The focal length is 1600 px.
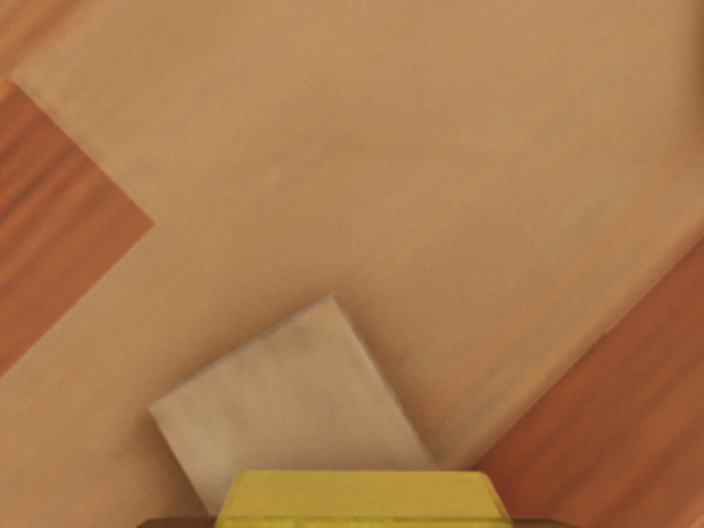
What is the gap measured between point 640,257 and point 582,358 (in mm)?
18

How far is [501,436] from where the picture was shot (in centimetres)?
24.3

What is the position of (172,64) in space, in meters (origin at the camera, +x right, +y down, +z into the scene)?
(-0.027, -0.030, 0.242)

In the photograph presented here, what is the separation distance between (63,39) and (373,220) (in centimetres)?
5.5

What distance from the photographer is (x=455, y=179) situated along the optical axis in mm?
242

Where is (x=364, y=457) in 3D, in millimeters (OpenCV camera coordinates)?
(2, 26, 213)

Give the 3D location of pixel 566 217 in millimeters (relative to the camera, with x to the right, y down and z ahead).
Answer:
(32, -7, 242)

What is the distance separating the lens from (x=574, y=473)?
0.796ft

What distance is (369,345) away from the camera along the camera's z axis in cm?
24.2

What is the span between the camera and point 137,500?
242 millimetres

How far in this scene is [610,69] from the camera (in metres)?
0.242

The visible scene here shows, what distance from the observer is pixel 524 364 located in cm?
24.2

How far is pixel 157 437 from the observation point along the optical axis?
242 millimetres

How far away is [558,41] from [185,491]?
8.9 centimetres

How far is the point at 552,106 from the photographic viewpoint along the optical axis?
24.2cm
